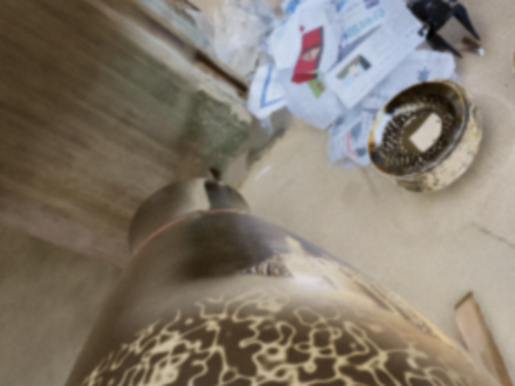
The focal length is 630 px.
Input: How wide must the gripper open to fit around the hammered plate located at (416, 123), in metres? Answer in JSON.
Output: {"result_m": 0.21}
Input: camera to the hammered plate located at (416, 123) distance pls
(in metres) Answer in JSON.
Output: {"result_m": 1.20}
